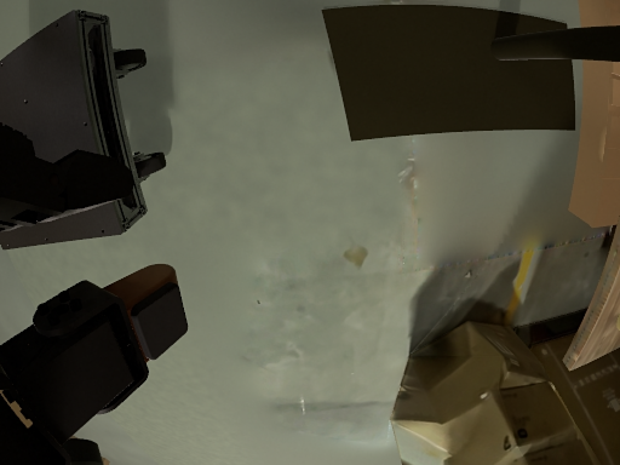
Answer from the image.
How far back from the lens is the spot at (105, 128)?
0.63m
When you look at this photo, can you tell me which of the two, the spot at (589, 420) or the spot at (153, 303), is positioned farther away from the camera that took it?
The spot at (589, 420)
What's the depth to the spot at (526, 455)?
0.57m
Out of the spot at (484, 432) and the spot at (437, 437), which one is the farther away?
The spot at (437, 437)
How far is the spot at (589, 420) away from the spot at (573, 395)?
0.15m
